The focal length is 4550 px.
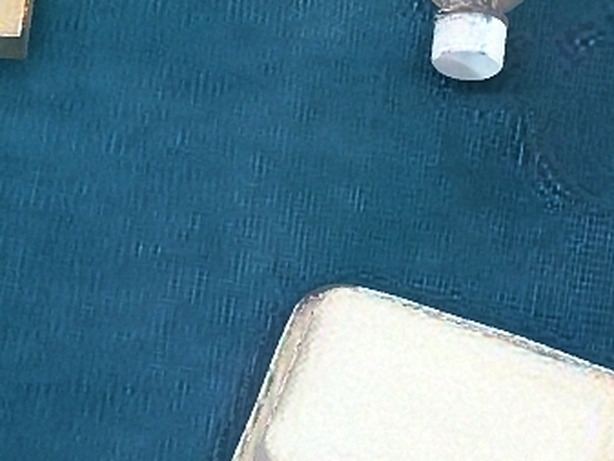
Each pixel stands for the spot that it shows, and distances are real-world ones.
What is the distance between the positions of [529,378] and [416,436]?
0.051m

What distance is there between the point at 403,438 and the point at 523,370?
0.183ft

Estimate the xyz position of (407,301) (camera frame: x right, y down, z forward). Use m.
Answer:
(0.041, 0.029, 1.871)

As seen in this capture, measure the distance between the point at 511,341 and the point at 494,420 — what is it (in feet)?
0.236

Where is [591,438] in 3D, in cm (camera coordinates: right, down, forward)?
(11.2, 8.2, 178.8)

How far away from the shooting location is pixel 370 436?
1.791 metres

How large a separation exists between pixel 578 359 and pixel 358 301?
0.341ft

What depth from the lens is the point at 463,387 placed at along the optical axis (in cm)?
179.9

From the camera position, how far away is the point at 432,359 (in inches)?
71.03

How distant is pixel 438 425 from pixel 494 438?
0.023 meters

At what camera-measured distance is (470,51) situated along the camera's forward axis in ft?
6.144

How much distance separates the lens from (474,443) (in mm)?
1789

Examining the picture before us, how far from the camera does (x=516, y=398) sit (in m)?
1.797

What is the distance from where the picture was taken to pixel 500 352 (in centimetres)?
180.5

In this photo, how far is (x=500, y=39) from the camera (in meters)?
1.881

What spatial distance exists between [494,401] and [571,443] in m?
0.035

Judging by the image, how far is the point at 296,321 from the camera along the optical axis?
6.128ft

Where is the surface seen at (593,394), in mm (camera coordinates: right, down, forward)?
(113, 65, 1797)
